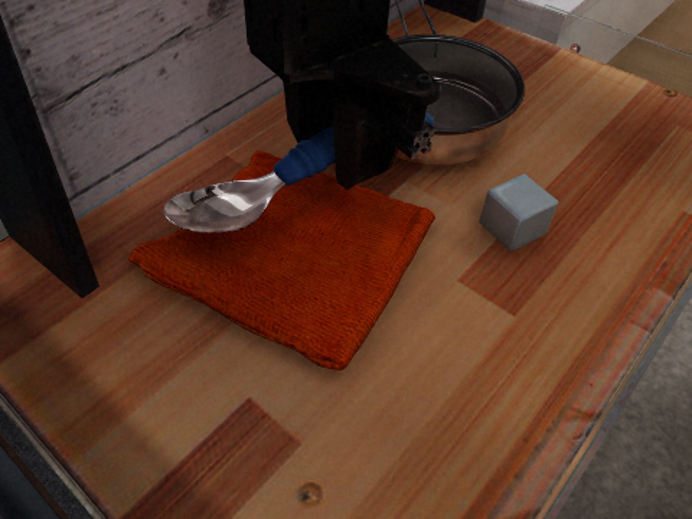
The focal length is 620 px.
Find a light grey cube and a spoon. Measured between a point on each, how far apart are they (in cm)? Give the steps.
Light grey cube: pixel (524, 216), depth ≈ 28.8 cm
Spoon: pixel (218, 208), depth ≈ 26.4 cm
Difference in the image plane ≈ 14.0 cm
Depth difference = 28.8 − 26.4 = 2.4 cm
Total distance = √(difference in the image plane² + depth difference²) = √(14.0² + 2.4²) = 14.2 cm
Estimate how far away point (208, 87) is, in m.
0.346
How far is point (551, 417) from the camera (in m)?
0.247
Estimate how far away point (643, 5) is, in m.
0.550
